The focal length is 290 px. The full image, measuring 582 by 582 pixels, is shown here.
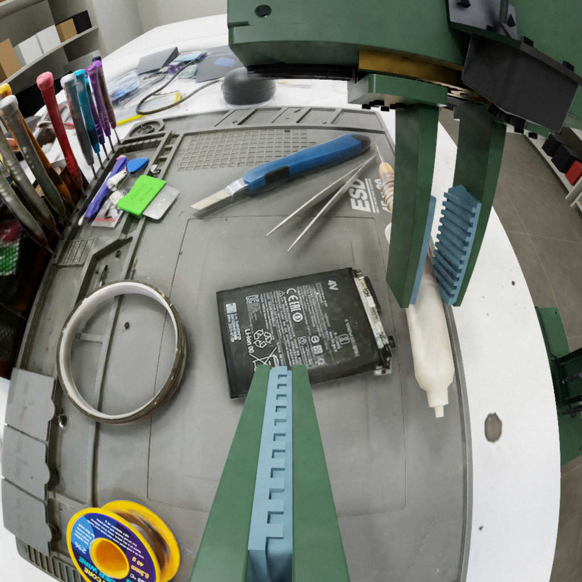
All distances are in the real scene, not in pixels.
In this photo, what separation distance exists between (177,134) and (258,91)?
107 mm

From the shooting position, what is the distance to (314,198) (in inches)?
7.75

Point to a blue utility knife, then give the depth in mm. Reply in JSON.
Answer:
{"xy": [253, 182], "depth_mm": 202}

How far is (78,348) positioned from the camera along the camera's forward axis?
0.152m

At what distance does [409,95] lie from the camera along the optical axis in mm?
65

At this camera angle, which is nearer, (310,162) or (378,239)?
(378,239)

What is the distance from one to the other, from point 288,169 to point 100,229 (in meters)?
0.164

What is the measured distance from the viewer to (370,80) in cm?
6.4

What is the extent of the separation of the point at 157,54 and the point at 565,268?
195.3 centimetres

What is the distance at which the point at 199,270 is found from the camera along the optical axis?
0.179m

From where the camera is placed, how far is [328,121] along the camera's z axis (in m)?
0.259

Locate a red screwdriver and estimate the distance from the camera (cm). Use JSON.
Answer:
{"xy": [55, 116], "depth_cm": 12.0}

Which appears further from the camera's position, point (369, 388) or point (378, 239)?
point (378, 239)

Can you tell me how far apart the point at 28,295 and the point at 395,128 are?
0.256 meters

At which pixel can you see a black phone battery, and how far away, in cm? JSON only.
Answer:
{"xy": [257, 318], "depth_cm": 15.6}

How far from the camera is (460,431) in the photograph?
129mm

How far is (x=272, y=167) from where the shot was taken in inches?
8.12

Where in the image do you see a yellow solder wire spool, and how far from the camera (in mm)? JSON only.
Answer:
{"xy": [119, 526], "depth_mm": 82}

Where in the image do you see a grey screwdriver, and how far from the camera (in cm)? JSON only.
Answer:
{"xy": [24, 141], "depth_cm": 10.1}

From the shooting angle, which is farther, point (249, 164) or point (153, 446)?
point (249, 164)

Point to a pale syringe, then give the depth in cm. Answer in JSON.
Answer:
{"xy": [429, 370], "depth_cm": 10.2}

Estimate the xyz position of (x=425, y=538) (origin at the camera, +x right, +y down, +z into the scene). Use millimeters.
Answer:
(71, 130, 99)

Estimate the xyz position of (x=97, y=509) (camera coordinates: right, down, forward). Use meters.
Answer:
(-0.090, 0.102, 0.084)
